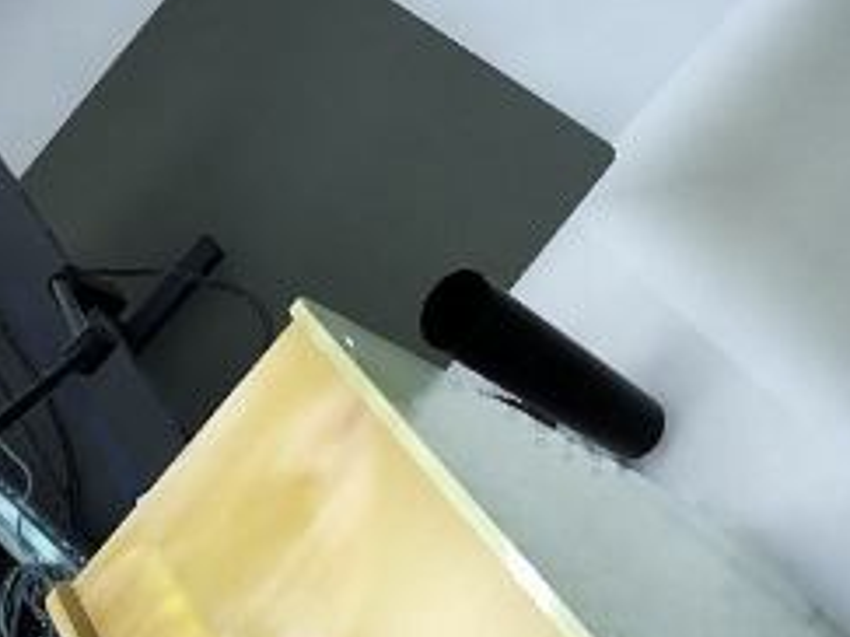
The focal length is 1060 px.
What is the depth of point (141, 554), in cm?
74.7
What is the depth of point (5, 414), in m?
0.929
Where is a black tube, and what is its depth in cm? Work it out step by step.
Location: (634, 425)
Opposite edges: (521, 401), (566, 333)
Span in the image = √((566 − 521)² + (401 − 333)²) = 82 px
Real span ≈ 11.3 cm
Depth = focal length × real span / span in the image = 1060 × 11.3 / 82 = 146.1 cm
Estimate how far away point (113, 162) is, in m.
2.544
